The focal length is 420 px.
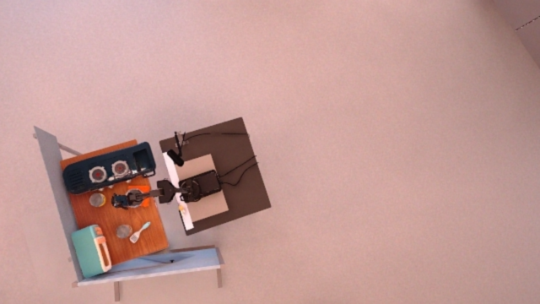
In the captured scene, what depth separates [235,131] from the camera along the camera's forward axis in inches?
91.68

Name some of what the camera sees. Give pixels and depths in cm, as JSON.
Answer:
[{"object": "dark blue toy stove", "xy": [85, 180], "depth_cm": 212.3}]

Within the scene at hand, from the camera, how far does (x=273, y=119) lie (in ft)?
10.20

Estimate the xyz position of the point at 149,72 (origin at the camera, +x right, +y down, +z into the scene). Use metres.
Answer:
(-0.865, -0.574, 3.011)

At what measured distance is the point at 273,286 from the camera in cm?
294.6

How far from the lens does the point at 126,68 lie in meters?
2.99

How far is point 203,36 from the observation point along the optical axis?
3.11 m

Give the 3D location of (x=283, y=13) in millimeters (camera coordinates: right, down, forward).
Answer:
(101, -1072, 3233)

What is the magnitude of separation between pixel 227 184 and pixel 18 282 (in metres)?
1.59

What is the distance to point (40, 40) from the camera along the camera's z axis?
2.92 m

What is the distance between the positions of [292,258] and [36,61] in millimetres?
2258

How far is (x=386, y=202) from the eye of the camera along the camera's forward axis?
316.0 cm

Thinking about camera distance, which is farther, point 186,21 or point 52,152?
point 186,21

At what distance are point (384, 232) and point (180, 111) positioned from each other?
5.744 ft

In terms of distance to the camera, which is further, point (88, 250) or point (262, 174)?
point (262, 174)

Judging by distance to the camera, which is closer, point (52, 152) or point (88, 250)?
point (88, 250)

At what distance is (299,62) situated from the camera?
3.20 meters

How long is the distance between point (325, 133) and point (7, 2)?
243.4 cm
